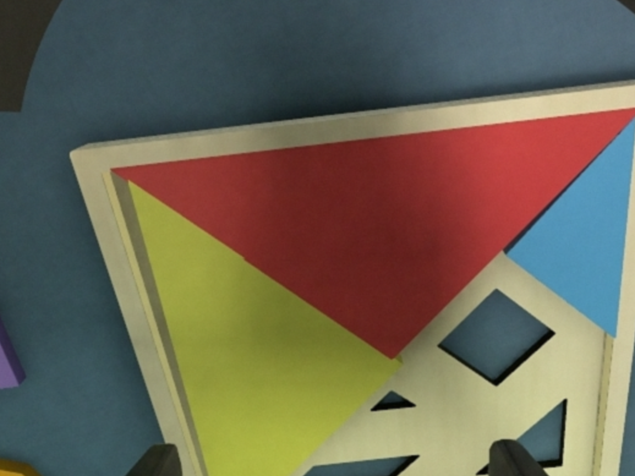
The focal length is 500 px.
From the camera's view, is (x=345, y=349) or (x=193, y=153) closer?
(x=193, y=153)

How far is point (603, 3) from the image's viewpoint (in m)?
0.11

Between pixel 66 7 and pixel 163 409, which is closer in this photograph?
pixel 66 7

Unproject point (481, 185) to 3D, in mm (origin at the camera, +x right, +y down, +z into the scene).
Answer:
(38, -12, 115)

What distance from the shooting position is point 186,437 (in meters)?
0.15

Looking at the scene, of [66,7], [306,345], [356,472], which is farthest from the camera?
[356,472]

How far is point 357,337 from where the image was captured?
132mm

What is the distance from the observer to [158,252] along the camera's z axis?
12.2 cm

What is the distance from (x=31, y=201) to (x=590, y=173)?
0.14 meters

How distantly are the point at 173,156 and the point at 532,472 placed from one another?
0.319 feet

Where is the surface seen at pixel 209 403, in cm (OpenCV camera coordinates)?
(-3.0, 4.6, 14.1)

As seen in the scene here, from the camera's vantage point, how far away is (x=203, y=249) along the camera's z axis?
12.2cm

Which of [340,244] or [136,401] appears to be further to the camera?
[136,401]

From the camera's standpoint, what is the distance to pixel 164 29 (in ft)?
0.35

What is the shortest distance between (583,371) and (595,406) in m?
0.01

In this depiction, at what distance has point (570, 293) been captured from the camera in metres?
0.13

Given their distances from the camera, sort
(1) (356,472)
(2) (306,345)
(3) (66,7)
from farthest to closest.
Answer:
1. (1) (356,472)
2. (2) (306,345)
3. (3) (66,7)

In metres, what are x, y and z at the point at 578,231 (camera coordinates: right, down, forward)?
(0.064, -0.002, 0.120)

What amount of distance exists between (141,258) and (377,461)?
0.10 meters

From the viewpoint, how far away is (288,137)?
0.11 meters

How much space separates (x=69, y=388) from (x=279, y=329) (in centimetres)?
6.7

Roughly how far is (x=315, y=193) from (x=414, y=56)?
0.126 feet

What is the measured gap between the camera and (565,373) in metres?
0.14
